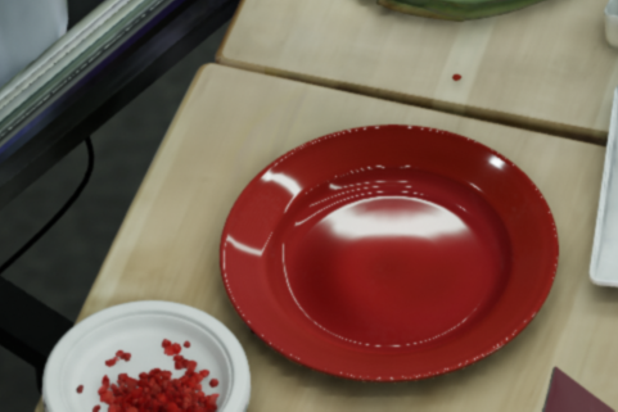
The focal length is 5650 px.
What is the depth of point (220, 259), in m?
4.314
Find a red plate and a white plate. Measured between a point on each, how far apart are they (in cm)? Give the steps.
Red plate: pixel (314, 241), depth ≈ 435.9 cm
White plate: pixel (143, 327), depth ≈ 427.8 cm
Gap across the image ≈ 13.7 cm
Depth gap = 435.9 − 427.8 = 8.1 cm
Straight-line distance = √(gap across the image² + depth gap²) = √(13.7² + 8.1²) = 15.9 cm
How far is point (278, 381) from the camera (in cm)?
426.7
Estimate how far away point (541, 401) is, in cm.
426.0
